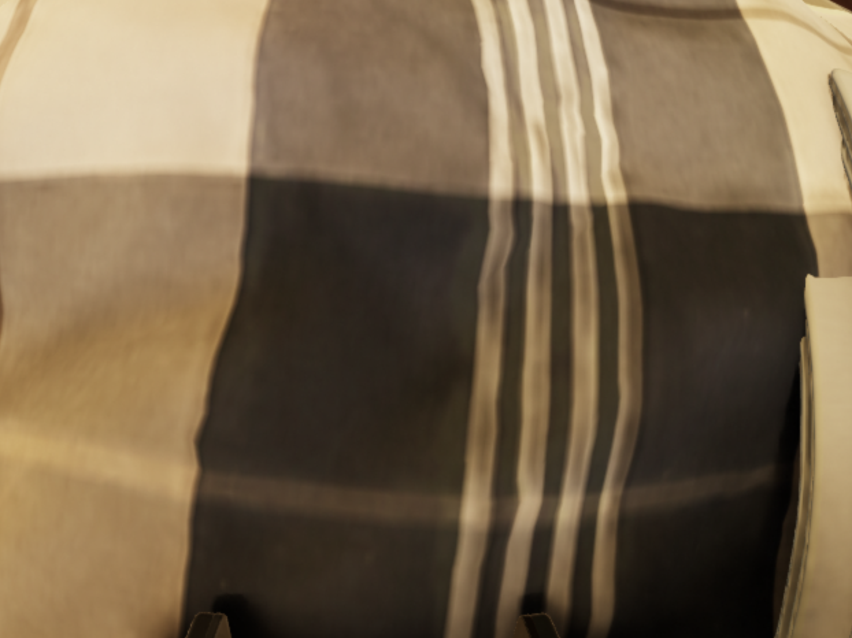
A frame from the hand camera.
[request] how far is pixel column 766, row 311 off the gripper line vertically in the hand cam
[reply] Up: 7.2 centimeters
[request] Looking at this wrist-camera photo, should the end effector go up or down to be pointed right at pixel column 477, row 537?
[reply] Up
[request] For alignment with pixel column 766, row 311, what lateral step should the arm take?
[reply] Right: 10.0 centimeters
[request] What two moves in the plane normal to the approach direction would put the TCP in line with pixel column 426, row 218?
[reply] Right: 1.2 centimeters, up: 9.1 centimeters
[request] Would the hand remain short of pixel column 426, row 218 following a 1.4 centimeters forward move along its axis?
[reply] Yep
